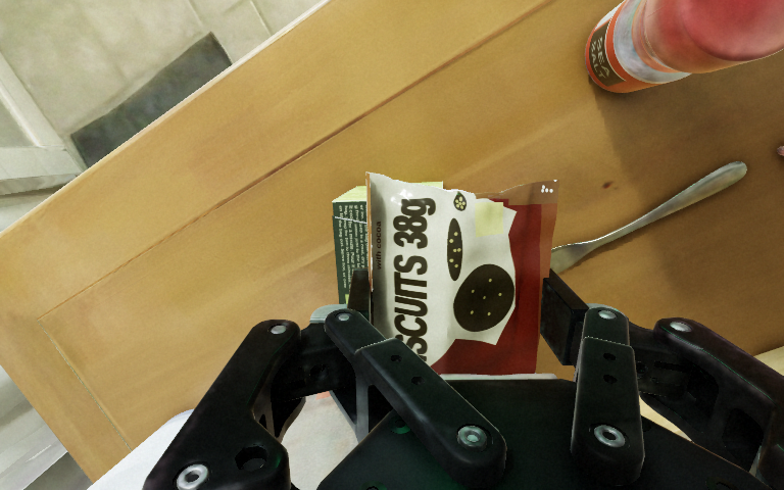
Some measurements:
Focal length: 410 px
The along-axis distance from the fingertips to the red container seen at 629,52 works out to 77 millimeters.
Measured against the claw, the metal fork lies right.
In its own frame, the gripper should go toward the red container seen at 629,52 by 103 millimeters right and 97 millimeters up.
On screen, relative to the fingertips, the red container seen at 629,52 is higher.
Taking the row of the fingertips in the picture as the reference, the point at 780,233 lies above it.
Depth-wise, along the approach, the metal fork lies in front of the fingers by 117 millimeters.
